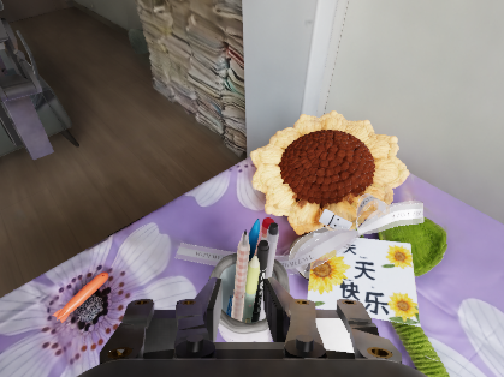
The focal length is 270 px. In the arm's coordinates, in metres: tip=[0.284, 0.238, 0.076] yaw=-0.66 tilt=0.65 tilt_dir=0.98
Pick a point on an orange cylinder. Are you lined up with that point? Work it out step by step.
Orange cylinder: at (95, 285)
Spot straight below the gripper: (247, 344)
Gap right in the picture ≈ -0.187 m
Gap up in the picture ≈ 0.069 m
Picture right, in the arm's axes = (cos(yaw), sin(yaw)) = (cos(-0.66), sin(-0.66)) = (0.790, -0.613)
Picture up, in the arm's axes = (-sin(yaw), cos(yaw)) = (0.613, 0.790)
Move = gap right · picture right + gap up · picture up = -0.187 · (0.790, -0.613) + 0.069 · (0.613, 0.790) = (-0.105, 0.169) m
Goal = tip + move = (0.284, 0.238) + (-0.105, 0.169) = (0.179, 0.407) m
Length of the move = √((-0.105)² + 0.169²) = 0.199 m
Lined up (within 0.02 m)? 0.199 ≥ 0.02, so no
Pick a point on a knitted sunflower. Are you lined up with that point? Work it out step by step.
Knitted sunflower: at (319, 155)
Spot straight below the gripper: (247, 344)
Gap right in the picture ≈ 0.101 m
Gap up in the picture ≈ 0.214 m
Picture right, in the arm's axes = (cos(yaw), sin(yaw)) = (cos(-0.66), sin(-0.66)) = (0.790, -0.613)
Picture up, in the arm's axes = (-sin(yaw), cos(yaw)) = (0.613, 0.790)
Move = gap right · picture right + gap up · picture up = 0.101 · (0.790, -0.613) + 0.214 · (0.613, 0.790) = (0.211, 0.107) m
Goal = tip + move = (0.284, 0.238) + (0.211, 0.107) = (0.495, 0.345) m
Length of the move = √(0.211² + 0.107²) = 0.237 m
Lined up (within 0.02 m)? 0.237 ≥ 0.02, so no
